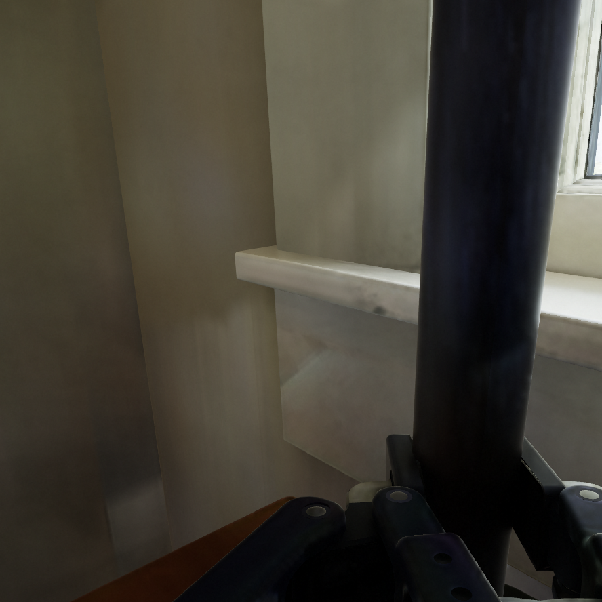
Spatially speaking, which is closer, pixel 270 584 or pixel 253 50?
pixel 270 584

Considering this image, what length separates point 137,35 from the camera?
559 mm

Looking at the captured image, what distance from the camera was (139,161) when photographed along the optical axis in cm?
61.2

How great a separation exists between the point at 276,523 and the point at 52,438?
630 millimetres

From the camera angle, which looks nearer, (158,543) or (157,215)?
(157,215)

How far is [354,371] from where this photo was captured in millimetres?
379

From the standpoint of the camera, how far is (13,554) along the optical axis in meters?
0.649

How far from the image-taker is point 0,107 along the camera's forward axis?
574 mm

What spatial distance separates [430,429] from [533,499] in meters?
0.030

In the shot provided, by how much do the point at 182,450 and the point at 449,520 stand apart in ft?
1.956

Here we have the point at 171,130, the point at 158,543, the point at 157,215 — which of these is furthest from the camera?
the point at 158,543

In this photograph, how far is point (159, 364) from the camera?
0.685m

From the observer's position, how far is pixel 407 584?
90 millimetres

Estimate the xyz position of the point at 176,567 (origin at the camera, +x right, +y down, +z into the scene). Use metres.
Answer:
(-0.079, 0.171, 0.346)

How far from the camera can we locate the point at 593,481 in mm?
261

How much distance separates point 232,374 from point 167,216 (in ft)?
0.592

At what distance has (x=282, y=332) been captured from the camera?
1.430ft

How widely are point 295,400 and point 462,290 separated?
13.17 inches

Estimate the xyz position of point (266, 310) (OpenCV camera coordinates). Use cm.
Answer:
(-3.0, 1.0, 48.4)

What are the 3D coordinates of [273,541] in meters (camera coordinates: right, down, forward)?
(-0.005, 0.046, 0.103)

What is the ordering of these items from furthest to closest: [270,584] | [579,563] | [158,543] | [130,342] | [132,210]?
[158,543], [130,342], [132,210], [579,563], [270,584]

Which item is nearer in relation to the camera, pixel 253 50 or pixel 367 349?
pixel 367 349

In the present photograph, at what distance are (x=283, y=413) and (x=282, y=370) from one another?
4.0 cm
